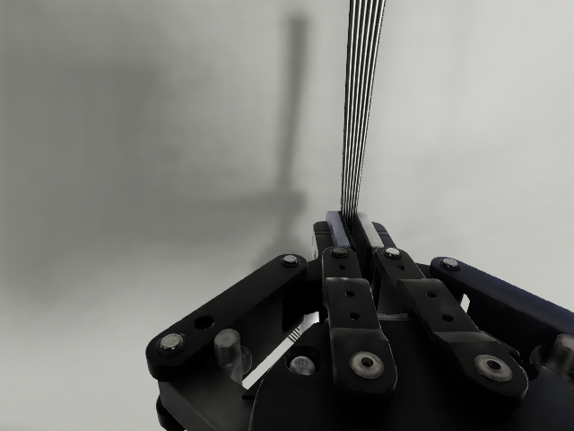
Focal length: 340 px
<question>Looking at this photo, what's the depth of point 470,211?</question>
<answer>The image puts point 470,211 at a depth of 20.7 cm.</answer>
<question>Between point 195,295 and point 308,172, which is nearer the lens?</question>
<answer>Between point 308,172 and point 195,295, the one that comes first in depth is point 308,172.</answer>
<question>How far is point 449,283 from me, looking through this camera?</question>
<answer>Point 449,283 lies at roughly 11.3 cm from the camera.</answer>
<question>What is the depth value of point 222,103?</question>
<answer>From where the picture was taken, point 222,103 is about 18.4 cm away.</answer>
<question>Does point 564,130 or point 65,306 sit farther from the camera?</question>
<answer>Comparing how far point 564,130 and point 65,306 are from the camera, the farther is point 65,306.</answer>
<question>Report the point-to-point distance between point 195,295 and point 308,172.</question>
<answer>The straight-line distance between point 195,295 and point 308,172 is 11.4 cm.</answer>
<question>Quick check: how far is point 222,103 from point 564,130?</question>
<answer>Between point 222,103 and point 564,130, the distance is 18.6 cm.</answer>
